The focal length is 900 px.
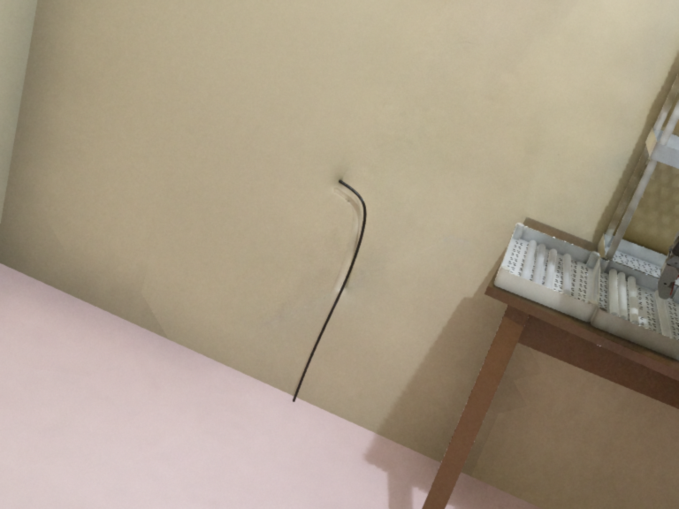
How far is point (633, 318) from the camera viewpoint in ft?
5.661

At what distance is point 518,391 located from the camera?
234.5cm

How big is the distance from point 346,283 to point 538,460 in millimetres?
694

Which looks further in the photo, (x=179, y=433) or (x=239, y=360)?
(x=239, y=360)

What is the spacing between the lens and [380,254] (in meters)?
2.348

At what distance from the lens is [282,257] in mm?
2439

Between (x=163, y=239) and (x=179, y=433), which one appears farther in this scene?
(x=163, y=239)

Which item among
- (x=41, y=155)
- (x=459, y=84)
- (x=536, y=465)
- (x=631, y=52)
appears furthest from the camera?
(x=41, y=155)

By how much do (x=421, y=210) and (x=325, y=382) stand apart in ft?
1.892

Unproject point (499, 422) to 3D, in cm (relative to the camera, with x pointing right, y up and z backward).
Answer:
(42.3, -44.7, -238.7)

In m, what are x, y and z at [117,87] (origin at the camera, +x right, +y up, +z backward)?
(-0.602, 0.454, -2.439)

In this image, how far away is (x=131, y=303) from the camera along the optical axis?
103.70 inches

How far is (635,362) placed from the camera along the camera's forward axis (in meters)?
1.703

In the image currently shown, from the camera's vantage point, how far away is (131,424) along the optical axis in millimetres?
2224

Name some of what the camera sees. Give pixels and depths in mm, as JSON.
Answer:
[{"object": "tall white shelf rack", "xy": [664, 145], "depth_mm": 1858}]

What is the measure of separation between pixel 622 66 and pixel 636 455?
98.1 centimetres

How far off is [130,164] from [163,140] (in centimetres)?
13.0

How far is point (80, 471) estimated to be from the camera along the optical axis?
2020mm
